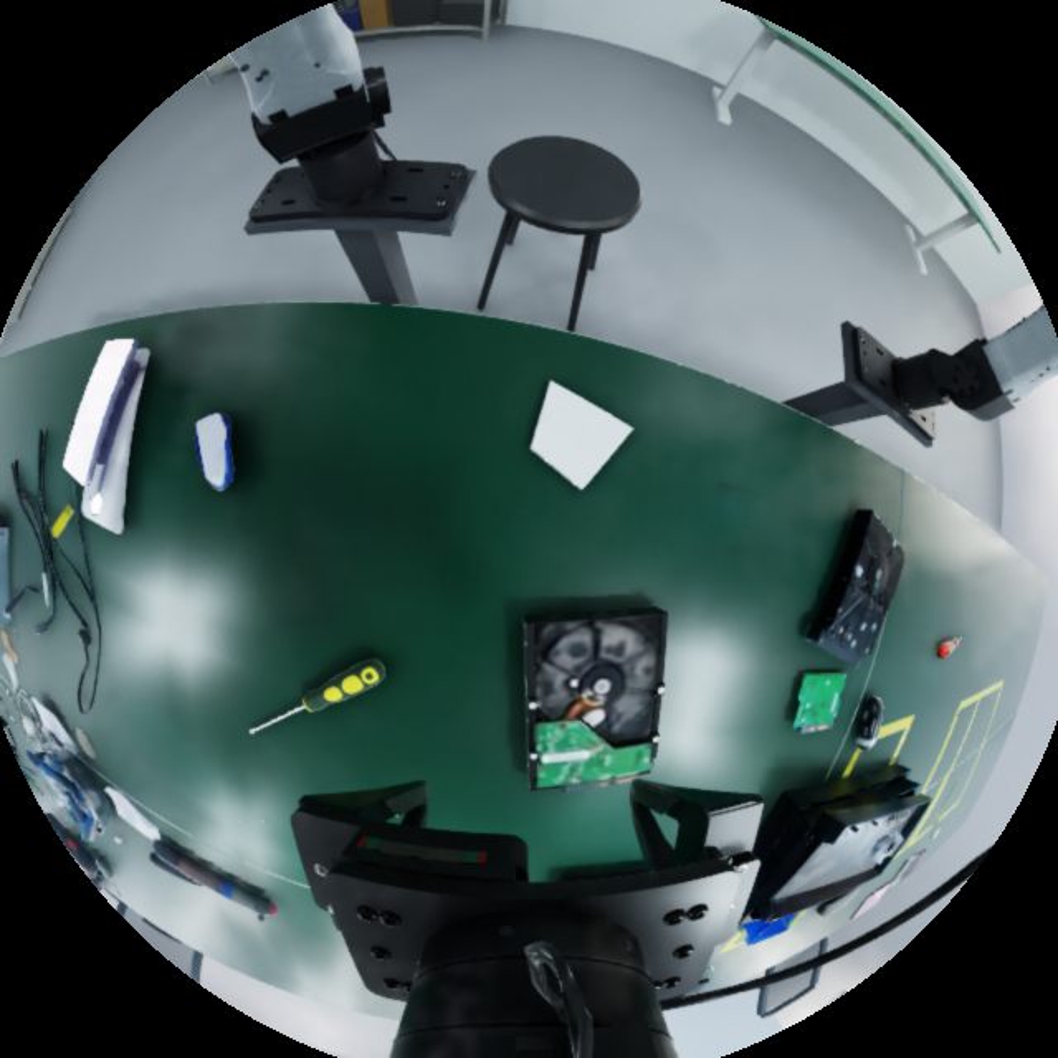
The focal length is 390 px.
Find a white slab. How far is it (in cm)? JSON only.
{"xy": [587, 443], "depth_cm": 26.4}
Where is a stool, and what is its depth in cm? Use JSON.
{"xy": [519, 181], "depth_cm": 53.1}
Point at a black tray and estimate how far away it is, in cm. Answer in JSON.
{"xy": [834, 827], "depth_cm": 22.4}
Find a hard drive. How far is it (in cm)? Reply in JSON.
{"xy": [624, 652], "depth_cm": 25.5}
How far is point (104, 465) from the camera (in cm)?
20.7
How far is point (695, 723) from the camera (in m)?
0.291
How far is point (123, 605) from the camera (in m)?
0.227
